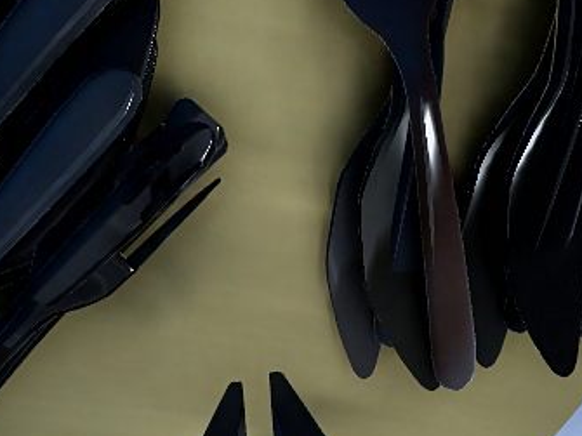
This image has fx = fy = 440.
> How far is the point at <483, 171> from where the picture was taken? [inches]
Around 4.4 in
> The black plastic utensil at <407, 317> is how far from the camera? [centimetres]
Around 12.0 cm
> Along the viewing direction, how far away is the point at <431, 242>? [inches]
Around 4.1 in
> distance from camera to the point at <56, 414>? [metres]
Around 0.132 m
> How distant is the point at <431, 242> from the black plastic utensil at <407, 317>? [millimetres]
Around 27 mm
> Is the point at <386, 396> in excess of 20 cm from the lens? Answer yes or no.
No
